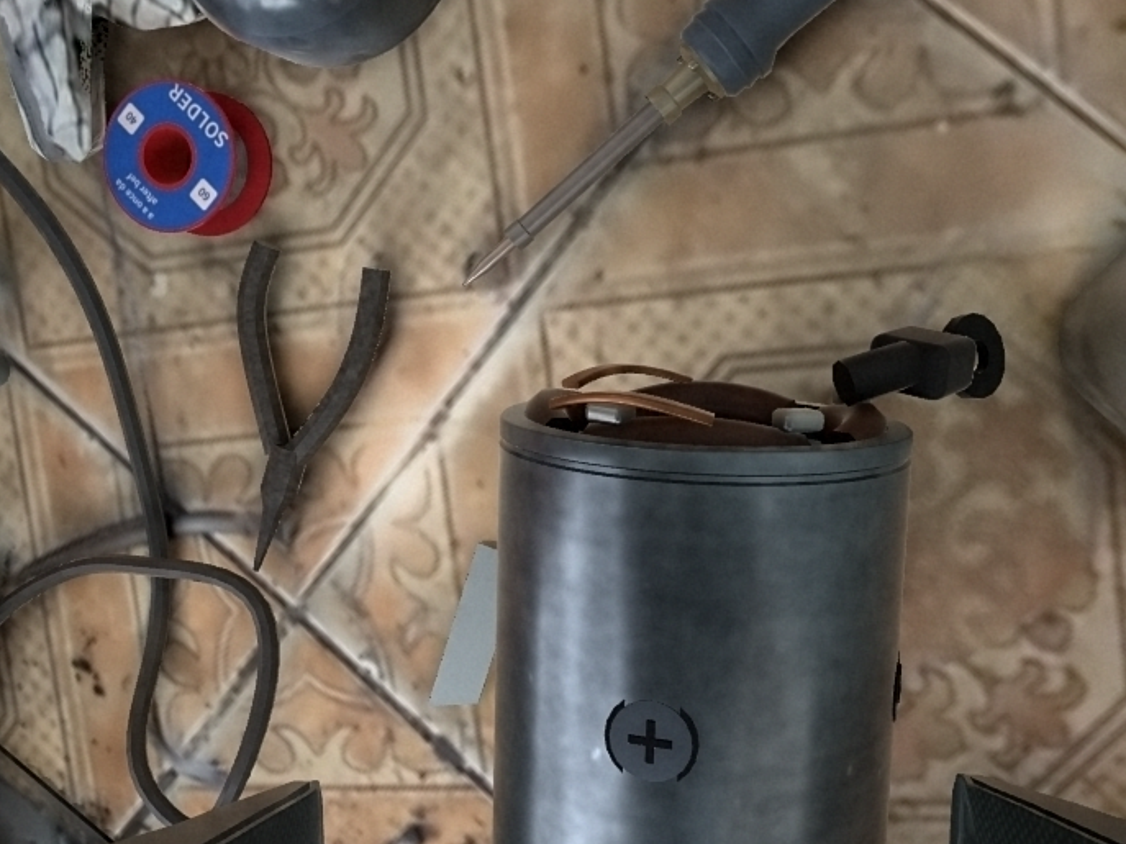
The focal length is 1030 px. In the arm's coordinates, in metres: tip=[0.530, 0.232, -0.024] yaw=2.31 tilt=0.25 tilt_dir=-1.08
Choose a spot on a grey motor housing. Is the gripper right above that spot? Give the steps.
Grey motor housing: pixel (653, 733)
Going straight down, the gripper lands at: (668, 760)
Offset right in the image ≈ -0.002 m
Offset up in the image ≈ 0.005 m
Image right, in the arm's axes = (cos(yaw), sin(yaw)) = (cos(2.31), sin(2.31)) = (-0.674, 0.739)
Image up, in the arm's axes = (-sin(yaw), cos(yaw)) = (-0.739, -0.674)
Move = offset right × image right + offset up × image up = -0.002 × (-0.674, 0.739) + 0.005 × (-0.739, -0.674) = (-0.002, -0.005) m
Target = tip + move = (0.530, 0.232) + (-0.002, -0.005) = (0.528, 0.227) m
Length of the move = √((-0.002)² + (-0.005)²) = 0.005 m
Lined up (within 0.02 m)? 0.005 < 0.02, so yes
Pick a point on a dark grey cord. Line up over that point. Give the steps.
Dark grey cord: pixel (69, 263)
Going straight down, the gripper lands at: (668, 760)
Offset right in the image ≈ -0.230 m
Offset up in the image ≈ 0.092 m
Image right, in the arm's axes = (cos(yaw), sin(yaw)) = (cos(2.31), sin(2.31)) = (-0.674, 0.739)
Image up, in the arm's axes = (-sin(yaw), cos(yaw)) = (-0.739, -0.674)
Move = offset right × image right + offset up × image up = -0.230 × (-0.674, 0.739) + 0.092 × (-0.739, -0.674) = (0.087, -0.232) m
Target = tip + move = (0.530, 0.232) + (0.087, -0.232) = (0.617, 0.000) m
Length of the move = √(0.087² + (-0.232)²) = 0.248 m
Already lined up (within 0.02 m)? 0.248 ≥ 0.02, so no
